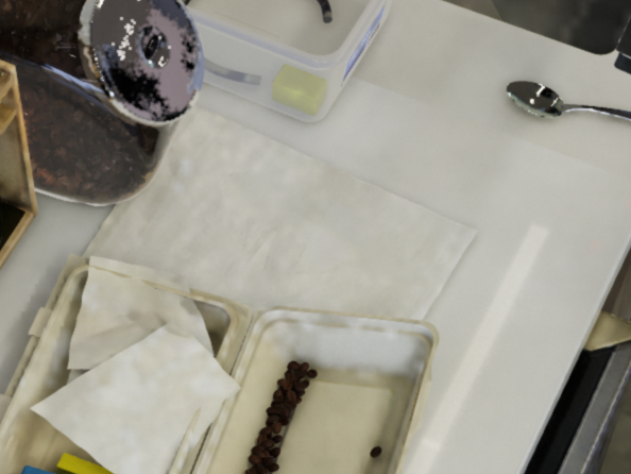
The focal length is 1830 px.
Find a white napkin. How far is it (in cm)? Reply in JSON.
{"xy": [120, 395], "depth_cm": 144.4}
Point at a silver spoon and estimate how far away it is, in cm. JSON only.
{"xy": [536, 98], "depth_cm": 165.3}
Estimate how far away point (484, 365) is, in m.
1.511
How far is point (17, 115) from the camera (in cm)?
148.6
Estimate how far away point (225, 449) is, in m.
1.447
